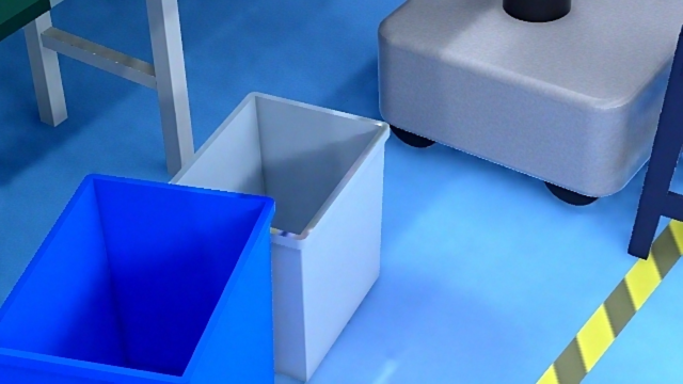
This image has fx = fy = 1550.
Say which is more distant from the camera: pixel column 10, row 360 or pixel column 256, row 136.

pixel column 256, row 136

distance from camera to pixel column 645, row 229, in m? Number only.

2.70

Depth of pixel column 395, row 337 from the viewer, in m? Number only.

2.59

